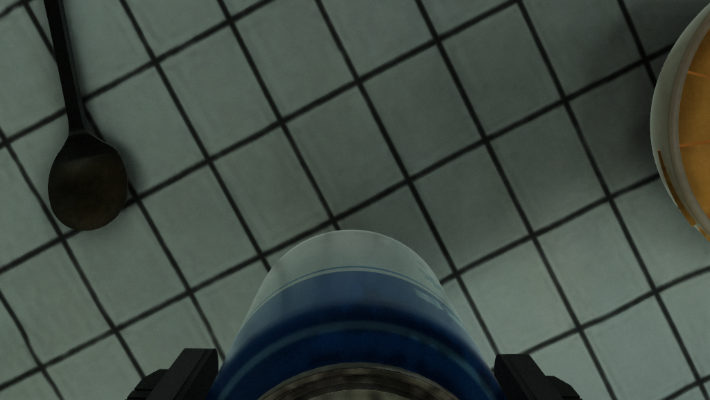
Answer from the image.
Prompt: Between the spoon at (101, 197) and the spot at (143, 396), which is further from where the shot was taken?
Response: the spoon at (101, 197)

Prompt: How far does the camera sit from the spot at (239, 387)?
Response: approximately 11.9cm

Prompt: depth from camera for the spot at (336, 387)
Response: approximately 11.2cm

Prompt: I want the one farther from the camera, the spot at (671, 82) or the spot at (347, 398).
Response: the spot at (671, 82)

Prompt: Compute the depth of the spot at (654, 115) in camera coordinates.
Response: approximately 23.9cm

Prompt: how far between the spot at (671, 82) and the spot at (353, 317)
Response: approximately 16.3cm

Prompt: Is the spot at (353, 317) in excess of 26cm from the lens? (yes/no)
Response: no

